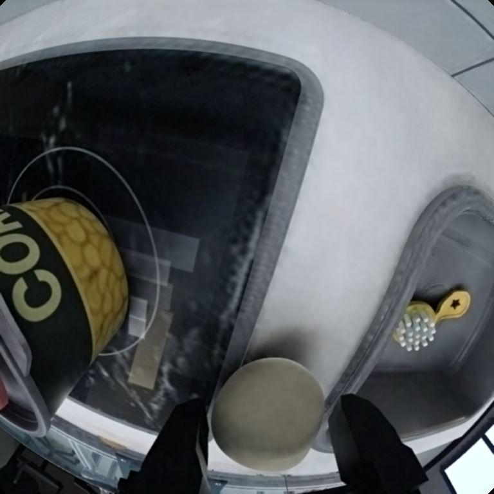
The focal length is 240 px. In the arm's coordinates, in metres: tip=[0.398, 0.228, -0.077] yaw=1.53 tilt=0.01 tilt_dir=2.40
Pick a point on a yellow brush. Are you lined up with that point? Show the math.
Yellow brush: pixel (422, 314)
Spot straight below the gripper: (267, 388)
Offset right in the picture: about 0.123 m
Offset up in the picture: about 0.002 m
Picture right, in the arm's axes = (cos(yaw), sin(yaw)) = (cos(1.53), sin(1.53)) = (0.041, 0.999)
Picture up, in the arm's axes = (-sin(yaw), cos(yaw)) = (-0.999, 0.041)
Move = offset right * picture right + offset up * picture up = 0.123 * (0.041, 0.999) + 0.002 * (-0.999, 0.041) = (0.003, 0.123) m
Goal = tip + move = (0.398, 0.228) + (0.003, 0.123) = (0.401, 0.351) m
Distance to move = sqrt(0.003^2 + 0.123^2) = 0.123 m
Lined up (within 0.02 m)? 0.123 >= 0.02, so no
